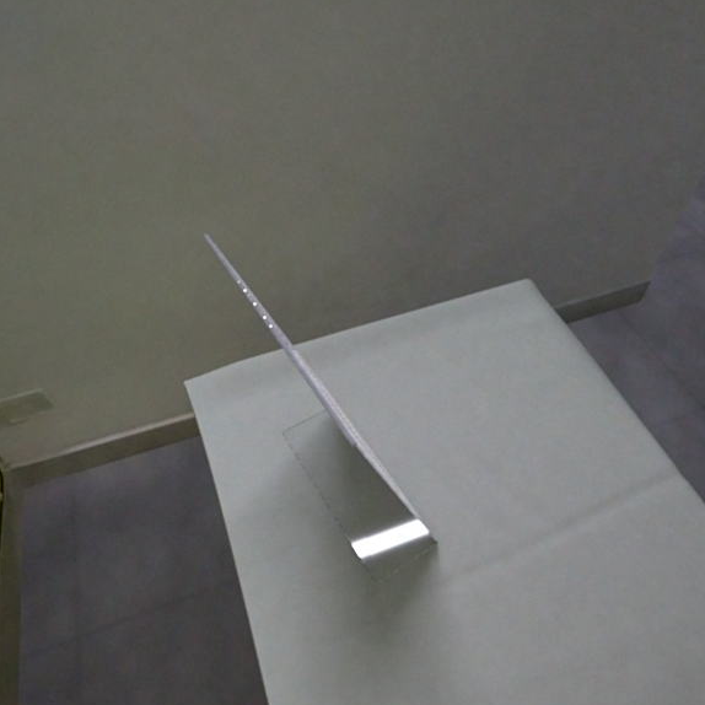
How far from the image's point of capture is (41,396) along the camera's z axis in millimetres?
1211

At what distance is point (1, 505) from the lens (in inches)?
51.37

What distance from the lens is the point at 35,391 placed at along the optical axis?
4.003 feet

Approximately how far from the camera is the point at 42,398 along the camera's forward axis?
3.980 ft
